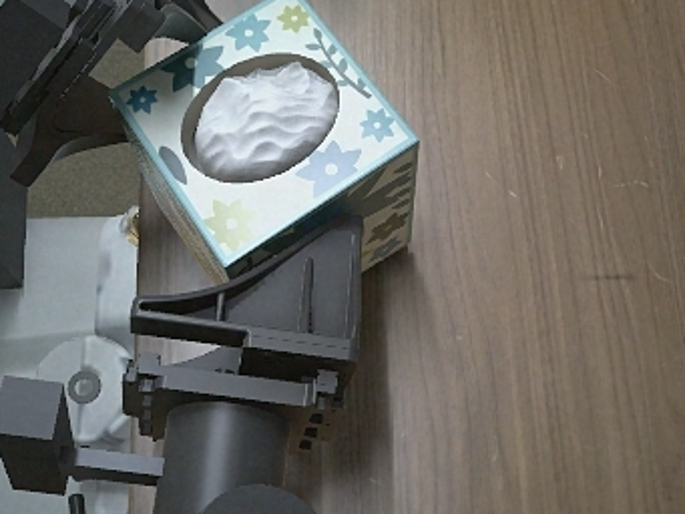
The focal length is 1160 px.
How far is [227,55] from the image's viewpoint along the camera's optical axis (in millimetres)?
567

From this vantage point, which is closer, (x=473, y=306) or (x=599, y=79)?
(x=473, y=306)

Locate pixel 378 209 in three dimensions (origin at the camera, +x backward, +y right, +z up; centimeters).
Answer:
(-58.6, 1.8, 2.4)

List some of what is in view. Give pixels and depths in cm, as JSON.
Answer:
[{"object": "floral tissue box", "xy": [270, 37], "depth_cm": 57.0}]

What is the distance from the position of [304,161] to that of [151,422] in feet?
0.467

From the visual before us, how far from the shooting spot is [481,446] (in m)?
0.632

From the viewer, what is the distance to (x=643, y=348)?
2.131 ft

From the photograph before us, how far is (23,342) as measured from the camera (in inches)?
46.36

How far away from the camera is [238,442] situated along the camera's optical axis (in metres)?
0.506

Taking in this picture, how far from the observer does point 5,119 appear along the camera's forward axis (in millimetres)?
527

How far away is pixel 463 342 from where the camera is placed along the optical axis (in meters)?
0.652

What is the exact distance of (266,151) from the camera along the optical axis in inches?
21.35

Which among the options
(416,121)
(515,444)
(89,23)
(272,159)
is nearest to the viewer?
(89,23)

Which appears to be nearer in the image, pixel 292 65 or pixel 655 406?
pixel 292 65

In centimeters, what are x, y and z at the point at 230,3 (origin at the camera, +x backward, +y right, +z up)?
(-72.7, -7.1, 16.0)

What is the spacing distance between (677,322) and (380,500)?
194 millimetres

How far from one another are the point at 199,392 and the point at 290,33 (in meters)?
0.186

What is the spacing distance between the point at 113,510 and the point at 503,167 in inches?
25.06
